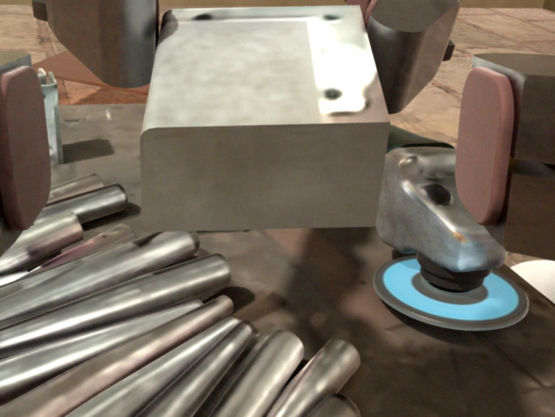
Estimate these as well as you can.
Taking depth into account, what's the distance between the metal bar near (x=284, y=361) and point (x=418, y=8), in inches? Approximately 7 in.
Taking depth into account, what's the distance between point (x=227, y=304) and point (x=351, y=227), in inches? Approximately 7 in.
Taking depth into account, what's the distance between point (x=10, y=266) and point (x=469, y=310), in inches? Approximately 11 in.
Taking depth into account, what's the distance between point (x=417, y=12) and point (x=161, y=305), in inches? Approximately 8 in.
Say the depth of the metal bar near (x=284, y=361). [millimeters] Approximately 328 mm.
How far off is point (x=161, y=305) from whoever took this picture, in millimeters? Approximately 356 mm.
